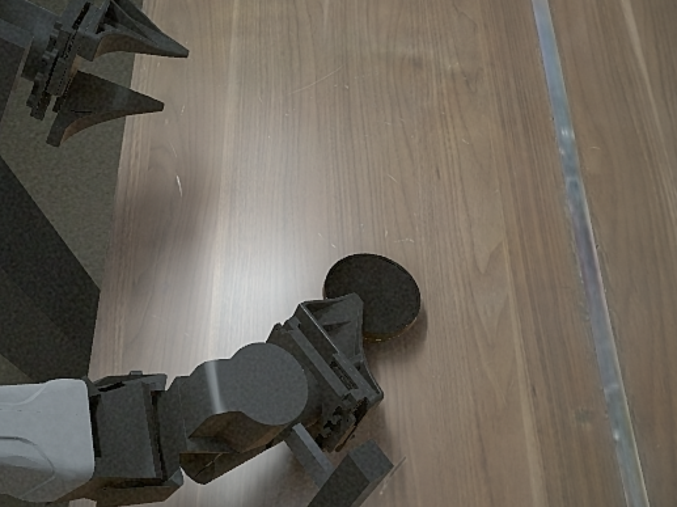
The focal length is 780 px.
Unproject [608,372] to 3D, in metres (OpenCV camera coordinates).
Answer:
(0.240, 0.106, 0.697)

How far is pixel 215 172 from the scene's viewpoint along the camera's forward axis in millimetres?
809

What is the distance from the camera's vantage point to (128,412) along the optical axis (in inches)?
20.22

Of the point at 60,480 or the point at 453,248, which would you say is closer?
the point at 60,480

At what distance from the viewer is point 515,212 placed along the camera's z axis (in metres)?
0.774

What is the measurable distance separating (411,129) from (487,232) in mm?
143

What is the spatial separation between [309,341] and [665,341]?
0.330m

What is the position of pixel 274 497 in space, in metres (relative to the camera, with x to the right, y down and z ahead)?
(-0.054, 0.205, 0.658)

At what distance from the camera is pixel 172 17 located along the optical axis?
909mm

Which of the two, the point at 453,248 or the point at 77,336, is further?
the point at 77,336

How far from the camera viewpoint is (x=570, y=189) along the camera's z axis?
0.784 meters

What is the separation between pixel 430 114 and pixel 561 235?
0.190 meters

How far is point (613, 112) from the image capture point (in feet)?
2.709

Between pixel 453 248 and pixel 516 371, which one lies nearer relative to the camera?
pixel 516 371

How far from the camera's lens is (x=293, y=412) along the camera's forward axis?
0.496 metres

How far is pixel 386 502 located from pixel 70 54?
0.434 meters

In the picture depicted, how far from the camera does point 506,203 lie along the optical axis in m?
0.780

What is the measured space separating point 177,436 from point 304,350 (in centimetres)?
12.6

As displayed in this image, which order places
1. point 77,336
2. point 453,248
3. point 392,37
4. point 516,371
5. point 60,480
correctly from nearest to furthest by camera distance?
1. point 60,480
2. point 516,371
3. point 453,248
4. point 392,37
5. point 77,336

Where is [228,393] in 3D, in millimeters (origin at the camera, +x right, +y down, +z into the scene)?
(-67, 86, 480)

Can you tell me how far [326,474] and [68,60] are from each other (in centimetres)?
35.8

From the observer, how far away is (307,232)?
0.773 metres

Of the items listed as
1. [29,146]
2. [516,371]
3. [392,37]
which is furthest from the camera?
[29,146]
